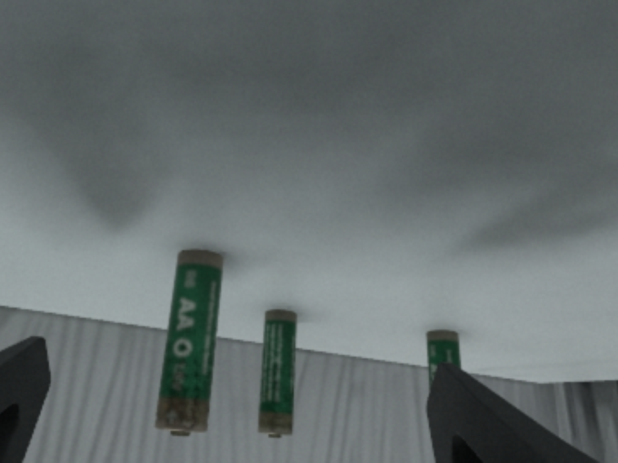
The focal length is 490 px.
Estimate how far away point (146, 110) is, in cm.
8.2
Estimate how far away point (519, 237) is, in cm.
12.0
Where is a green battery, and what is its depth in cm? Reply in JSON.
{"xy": [186, 335], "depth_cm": 13.3}
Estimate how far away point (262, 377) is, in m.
0.202
